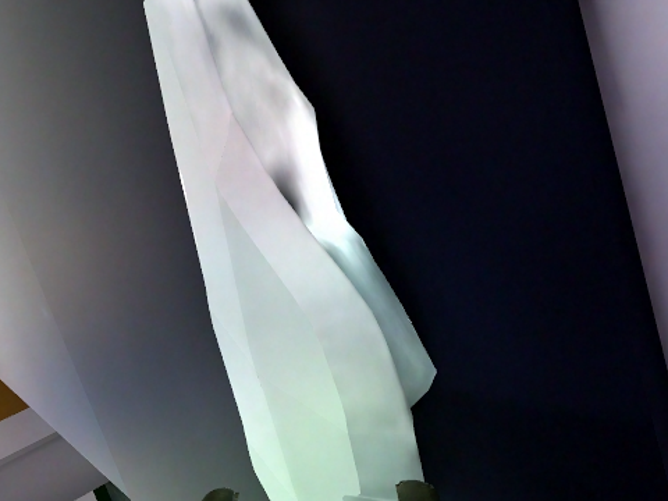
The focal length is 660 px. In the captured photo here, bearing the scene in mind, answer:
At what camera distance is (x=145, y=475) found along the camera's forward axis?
340 millimetres

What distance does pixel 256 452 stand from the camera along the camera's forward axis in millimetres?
156

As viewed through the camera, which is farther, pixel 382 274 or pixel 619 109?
pixel 382 274

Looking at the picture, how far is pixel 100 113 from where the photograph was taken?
0.604ft

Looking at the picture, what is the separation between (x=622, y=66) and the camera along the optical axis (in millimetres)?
66

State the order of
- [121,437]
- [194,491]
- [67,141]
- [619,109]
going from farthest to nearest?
[121,437]
[194,491]
[67,141]
[619,109]

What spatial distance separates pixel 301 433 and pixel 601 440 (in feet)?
0.18

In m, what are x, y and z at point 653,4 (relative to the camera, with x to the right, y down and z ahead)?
(0.030, -0.023, 0.062)

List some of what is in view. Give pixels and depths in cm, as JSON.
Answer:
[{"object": "white rag", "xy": [262, 163], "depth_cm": 10.1}]

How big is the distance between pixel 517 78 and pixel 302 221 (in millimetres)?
40

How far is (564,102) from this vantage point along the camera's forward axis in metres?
0.07

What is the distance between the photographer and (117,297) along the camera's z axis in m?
0.25

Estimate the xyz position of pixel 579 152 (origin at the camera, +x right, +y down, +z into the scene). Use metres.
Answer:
(0.025, -0.010, 0.067)

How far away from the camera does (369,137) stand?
93mm

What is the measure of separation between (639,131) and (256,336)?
70 millimetres

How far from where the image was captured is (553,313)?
0.08 meters

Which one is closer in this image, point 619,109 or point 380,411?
point 619,109

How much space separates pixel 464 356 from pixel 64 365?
46.8 cm
